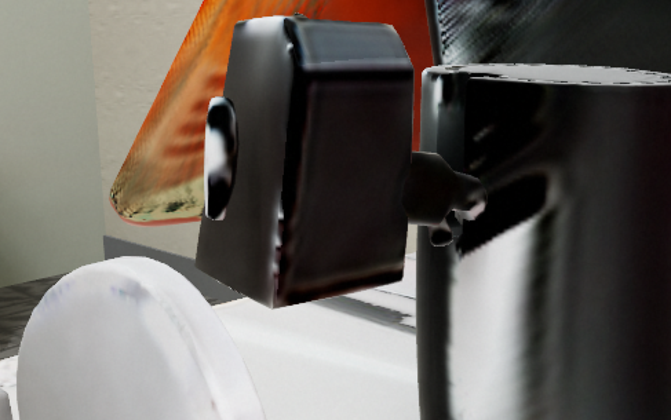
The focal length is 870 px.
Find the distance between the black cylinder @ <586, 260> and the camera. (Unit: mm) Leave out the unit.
116
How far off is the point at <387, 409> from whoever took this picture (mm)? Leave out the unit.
176
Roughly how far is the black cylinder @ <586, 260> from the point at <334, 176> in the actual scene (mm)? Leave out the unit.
37
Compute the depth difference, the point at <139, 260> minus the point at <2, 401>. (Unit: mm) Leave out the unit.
-21
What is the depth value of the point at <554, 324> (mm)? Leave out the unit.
118
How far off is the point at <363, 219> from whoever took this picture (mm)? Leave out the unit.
110
